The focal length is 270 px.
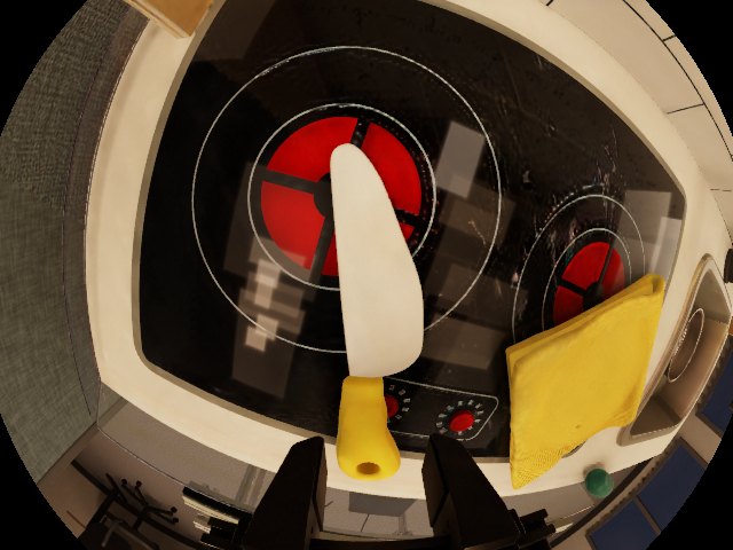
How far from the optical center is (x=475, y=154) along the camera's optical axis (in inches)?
3.04

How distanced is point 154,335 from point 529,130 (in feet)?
0.573

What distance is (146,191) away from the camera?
79 mm

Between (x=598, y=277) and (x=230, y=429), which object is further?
(x=230, y=429)

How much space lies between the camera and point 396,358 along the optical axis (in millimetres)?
88

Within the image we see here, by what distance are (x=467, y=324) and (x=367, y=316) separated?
37 mm

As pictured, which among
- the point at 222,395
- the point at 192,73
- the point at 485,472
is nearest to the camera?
the point at 192,73

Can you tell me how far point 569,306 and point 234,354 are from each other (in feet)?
0.455

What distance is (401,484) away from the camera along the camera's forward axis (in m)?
0.121

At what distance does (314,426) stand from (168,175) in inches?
4.67

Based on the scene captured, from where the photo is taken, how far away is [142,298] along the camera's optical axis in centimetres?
9.0

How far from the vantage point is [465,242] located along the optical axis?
84 millimetres

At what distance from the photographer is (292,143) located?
0.251ft

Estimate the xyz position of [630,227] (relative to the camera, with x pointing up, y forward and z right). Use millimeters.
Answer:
(22, 81, 123)

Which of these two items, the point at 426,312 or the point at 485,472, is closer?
the point at 426,312

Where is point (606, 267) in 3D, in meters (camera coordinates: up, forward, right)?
(0.003, 0.086, 0.106)

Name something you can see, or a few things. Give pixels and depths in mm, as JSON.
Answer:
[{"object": "toy knife", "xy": [365, 205], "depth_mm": 78}, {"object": "yellow cloth", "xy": [552, 415], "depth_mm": 97}, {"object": "green rounded cylinder", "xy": [596, 477], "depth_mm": 119}]

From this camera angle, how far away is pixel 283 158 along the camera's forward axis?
0.078 metres
